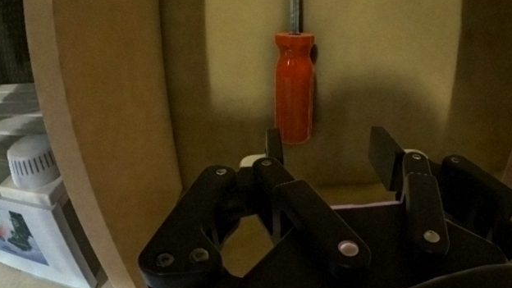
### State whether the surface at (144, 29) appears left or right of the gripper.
Hmm, left.

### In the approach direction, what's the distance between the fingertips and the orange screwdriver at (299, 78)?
About 5.5 centimetres, forward only.

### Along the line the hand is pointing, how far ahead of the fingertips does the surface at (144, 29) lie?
About 4.8 centimetres along the axis.

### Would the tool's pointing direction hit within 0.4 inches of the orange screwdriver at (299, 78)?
no

